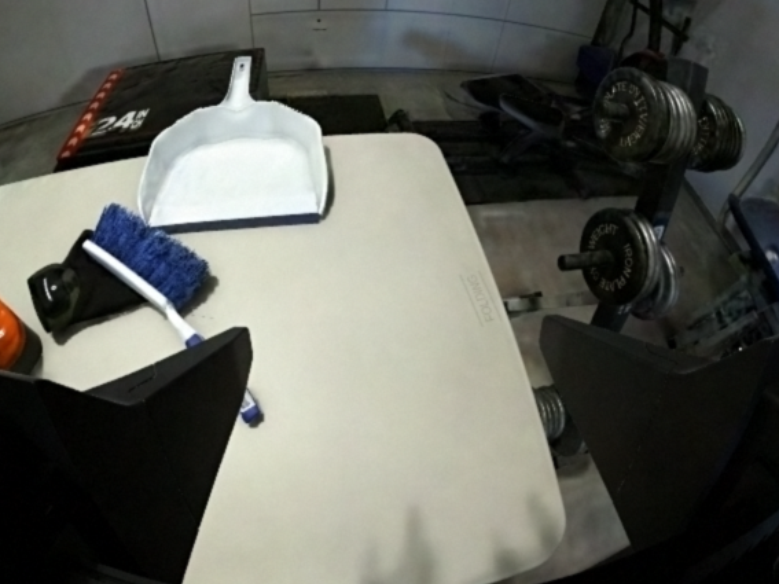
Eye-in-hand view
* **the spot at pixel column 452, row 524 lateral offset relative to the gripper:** Right by 7.4 cm.
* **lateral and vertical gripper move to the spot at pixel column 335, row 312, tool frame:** Left by 3.7 cm and down by 11.9 cm.
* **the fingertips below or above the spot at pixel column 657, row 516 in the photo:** Above.
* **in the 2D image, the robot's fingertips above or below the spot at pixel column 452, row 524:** Above.
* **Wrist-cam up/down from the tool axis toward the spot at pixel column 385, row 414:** Down.
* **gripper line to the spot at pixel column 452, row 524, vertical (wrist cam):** Down by 26.0 cm.
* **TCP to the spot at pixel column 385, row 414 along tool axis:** 19.9 cm.
